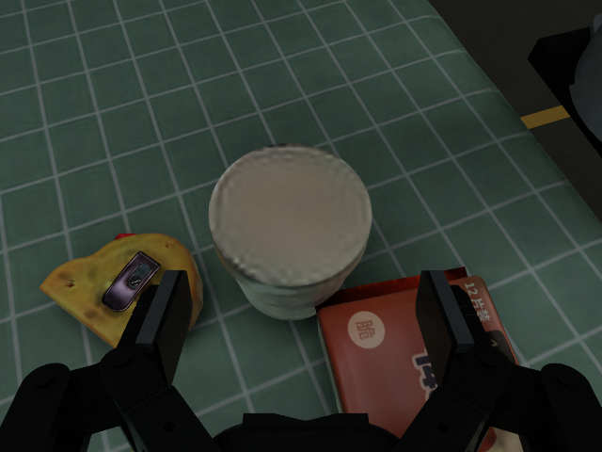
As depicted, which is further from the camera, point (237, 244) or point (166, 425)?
point (237, 244)

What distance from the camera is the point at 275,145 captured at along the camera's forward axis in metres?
0.226

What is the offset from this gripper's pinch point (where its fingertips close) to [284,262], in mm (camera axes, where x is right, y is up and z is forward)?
(-8, 4, 26)

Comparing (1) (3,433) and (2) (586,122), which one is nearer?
(1) (3,433)

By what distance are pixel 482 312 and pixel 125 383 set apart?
0.571 feet

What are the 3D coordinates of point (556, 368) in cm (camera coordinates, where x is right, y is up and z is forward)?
(6.9, -3.8, 12.0)

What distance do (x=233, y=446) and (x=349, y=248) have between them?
11.3 cm

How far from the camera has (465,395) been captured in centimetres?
11.3

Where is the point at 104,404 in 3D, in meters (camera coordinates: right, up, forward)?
(-0.053, -0.048, 0.121)

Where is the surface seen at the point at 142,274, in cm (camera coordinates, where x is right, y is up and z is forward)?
(-8.7, -2.6, 24.3)

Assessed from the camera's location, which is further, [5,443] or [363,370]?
[363,370]

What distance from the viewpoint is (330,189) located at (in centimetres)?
21.5

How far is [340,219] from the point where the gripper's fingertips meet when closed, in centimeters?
4.6

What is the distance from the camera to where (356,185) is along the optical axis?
0.216 m

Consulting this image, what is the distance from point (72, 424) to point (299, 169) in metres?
0.142

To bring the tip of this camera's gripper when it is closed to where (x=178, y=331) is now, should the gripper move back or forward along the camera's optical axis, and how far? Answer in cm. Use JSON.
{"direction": "back", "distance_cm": 2.0}

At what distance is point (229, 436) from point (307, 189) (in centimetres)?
13.0

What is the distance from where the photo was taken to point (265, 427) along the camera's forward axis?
0.107m

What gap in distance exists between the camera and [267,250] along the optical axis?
0.200m

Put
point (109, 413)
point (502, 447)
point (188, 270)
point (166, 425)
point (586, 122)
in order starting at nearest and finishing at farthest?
point (166, 425) → point (109, 413) → point (502, 447) → point (188, 270) → point (586, 122)

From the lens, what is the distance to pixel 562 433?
10.5cm

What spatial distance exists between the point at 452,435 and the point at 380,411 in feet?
0.363

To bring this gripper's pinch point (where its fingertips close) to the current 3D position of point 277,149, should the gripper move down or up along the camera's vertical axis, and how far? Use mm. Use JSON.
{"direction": "up", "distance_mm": 59}

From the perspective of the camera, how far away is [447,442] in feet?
0.319

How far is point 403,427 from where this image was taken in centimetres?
20.0

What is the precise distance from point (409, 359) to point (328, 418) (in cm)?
11.4

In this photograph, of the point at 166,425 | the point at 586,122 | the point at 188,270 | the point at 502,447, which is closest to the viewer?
the point at 166,425
